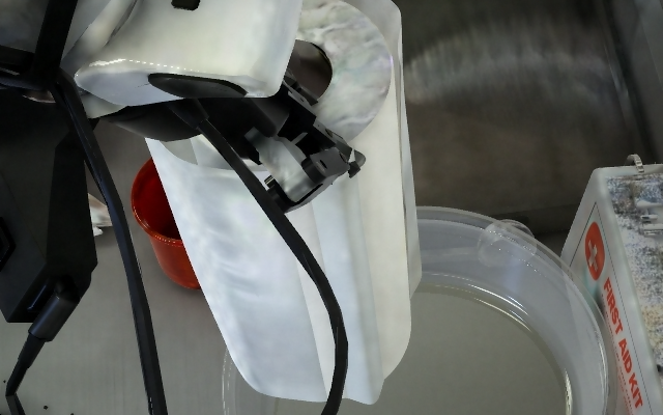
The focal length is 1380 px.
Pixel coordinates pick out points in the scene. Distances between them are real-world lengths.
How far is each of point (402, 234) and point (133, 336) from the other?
32.6 cm

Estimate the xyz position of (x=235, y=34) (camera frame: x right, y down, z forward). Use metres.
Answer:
(-0.032, -0.057, 0.456)

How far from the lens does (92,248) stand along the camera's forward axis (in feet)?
1.678

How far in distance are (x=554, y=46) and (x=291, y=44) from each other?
70.7cm

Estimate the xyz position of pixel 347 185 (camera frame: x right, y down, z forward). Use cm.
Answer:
(0.8, -1.0, 65.1)

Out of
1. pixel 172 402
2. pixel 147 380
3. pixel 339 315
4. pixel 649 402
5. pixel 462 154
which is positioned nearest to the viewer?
pixel 147 380

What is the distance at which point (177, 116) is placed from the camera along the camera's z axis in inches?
20.78

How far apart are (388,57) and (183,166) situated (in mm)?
111

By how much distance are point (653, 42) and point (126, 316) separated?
0.442 m

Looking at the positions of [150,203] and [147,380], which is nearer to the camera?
[147,380]

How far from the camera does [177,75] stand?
0.462m

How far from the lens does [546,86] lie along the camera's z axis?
1.120 meters

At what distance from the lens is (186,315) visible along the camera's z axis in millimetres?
1039

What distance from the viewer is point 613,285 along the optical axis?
2.970ft

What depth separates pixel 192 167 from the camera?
65.0 centimetres

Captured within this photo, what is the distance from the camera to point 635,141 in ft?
3.506

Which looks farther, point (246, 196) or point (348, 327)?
point (348, 327)

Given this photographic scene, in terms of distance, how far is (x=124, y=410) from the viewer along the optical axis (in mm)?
1002

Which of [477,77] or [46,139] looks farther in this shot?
[477,77]

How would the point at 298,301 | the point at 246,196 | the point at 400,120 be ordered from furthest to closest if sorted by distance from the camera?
the point at 298,301 → the point at 400,120 → the point at 246,196

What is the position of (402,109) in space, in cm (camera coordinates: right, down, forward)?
(3.8, -5.2, 73.5)

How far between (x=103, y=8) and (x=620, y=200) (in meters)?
0.533

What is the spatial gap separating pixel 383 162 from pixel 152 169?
0.372 meters
